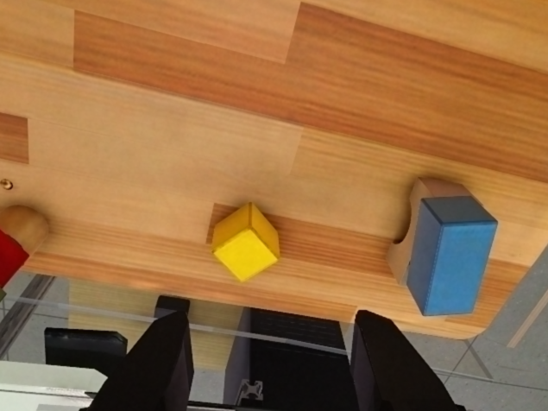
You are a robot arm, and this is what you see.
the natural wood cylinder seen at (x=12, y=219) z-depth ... 9.1 inches
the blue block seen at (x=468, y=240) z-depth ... 7.9 inches
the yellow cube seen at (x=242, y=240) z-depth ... 9.0 inches
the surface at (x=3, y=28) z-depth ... 7.8 inches
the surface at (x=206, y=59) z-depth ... 8.2 inches
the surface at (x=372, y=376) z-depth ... 4.2 inches
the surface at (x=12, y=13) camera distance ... 7.7 inches
